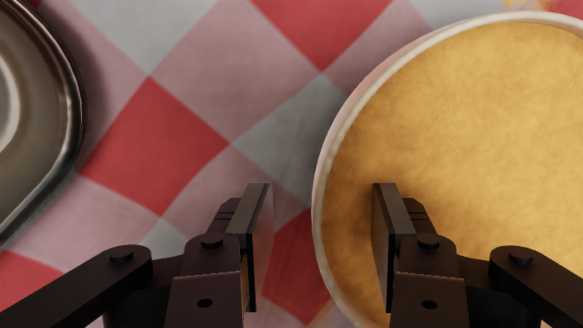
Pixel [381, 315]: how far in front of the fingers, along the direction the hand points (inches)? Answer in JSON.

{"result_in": 0.3}

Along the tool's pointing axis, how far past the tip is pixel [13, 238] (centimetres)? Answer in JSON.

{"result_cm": 2.2}

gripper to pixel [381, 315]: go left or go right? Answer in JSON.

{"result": "right"}

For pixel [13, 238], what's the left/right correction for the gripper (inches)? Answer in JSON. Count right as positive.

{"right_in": -4.4}

